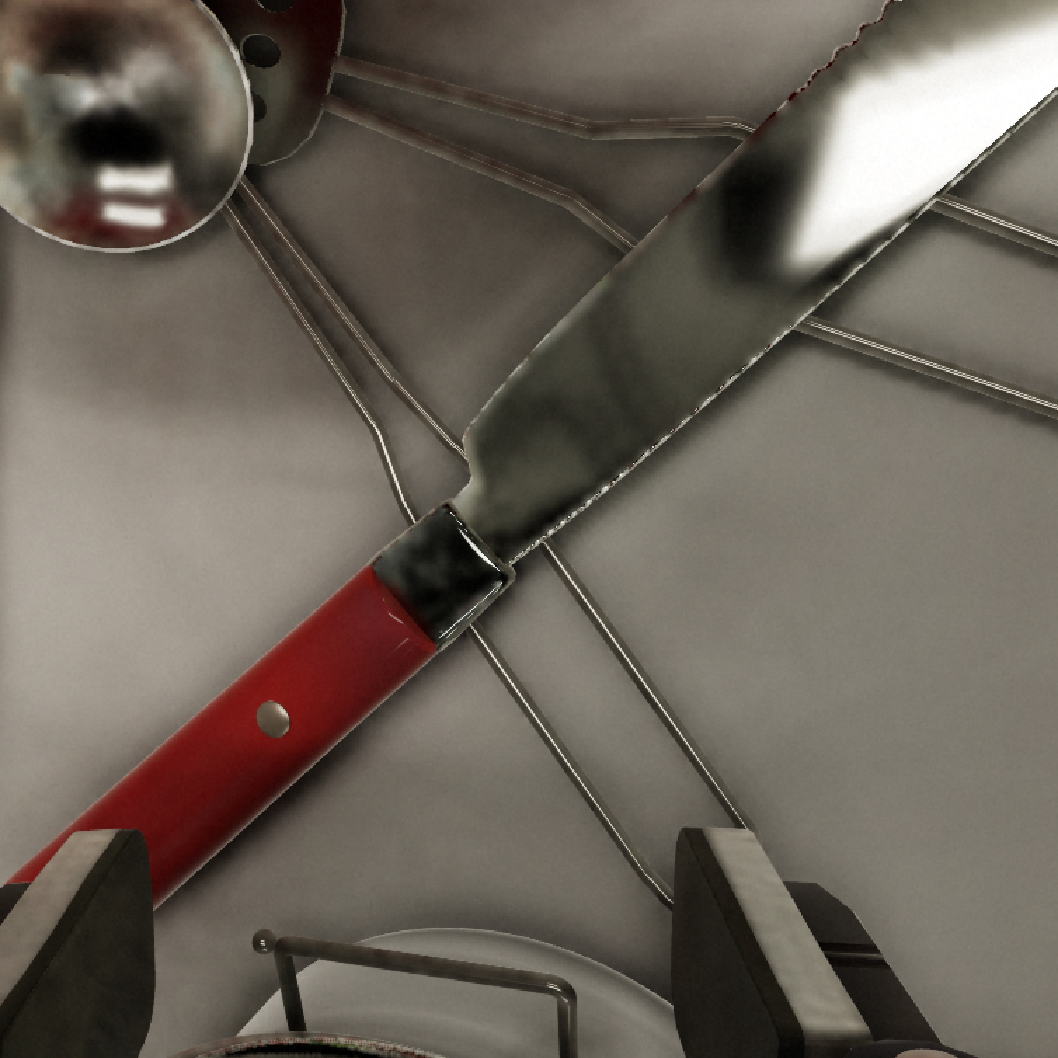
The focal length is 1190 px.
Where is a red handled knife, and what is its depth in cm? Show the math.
Position in the image: (707, 275)
Edges: (517, 367), (618, 480)
Size in the image = √((618 − 517)² + (480 − 367)²) = 152 px
Physical size ≈ 1.7 cm
Distance = focal length × physical size / size in the image = 1190 × 1.7 / 152 = 13.3 cm
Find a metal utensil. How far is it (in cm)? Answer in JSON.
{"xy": [48, 124], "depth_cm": 13.9}
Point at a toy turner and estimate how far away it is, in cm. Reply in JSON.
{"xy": [306, 47], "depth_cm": 13.6}
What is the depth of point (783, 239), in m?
0.119
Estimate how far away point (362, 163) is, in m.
0.140
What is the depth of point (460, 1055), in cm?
12.5
